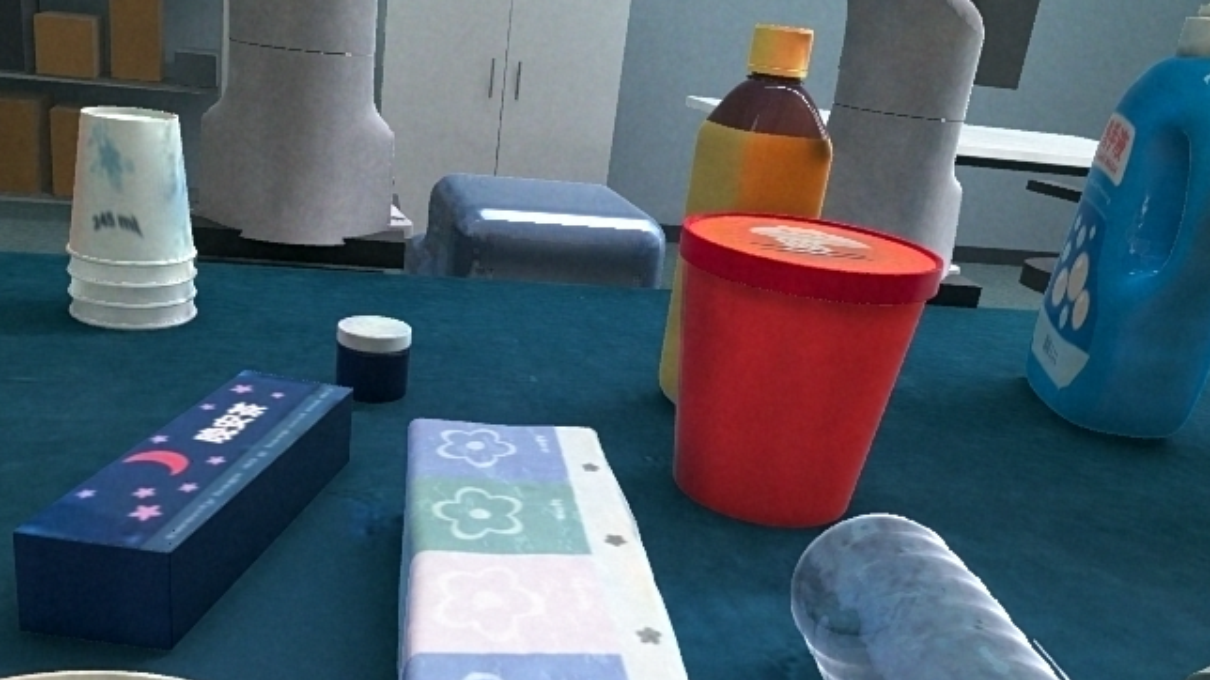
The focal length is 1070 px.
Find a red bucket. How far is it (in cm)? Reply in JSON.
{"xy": [801, 397], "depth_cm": 45.1}
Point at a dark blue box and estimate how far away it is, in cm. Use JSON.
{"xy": [168, 510], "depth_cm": 35.4}
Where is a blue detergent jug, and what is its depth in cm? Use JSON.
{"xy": [1133, 290], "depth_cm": 61.3}
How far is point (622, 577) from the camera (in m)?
0.33
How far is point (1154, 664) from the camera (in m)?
0.41
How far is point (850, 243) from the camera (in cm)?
49.2
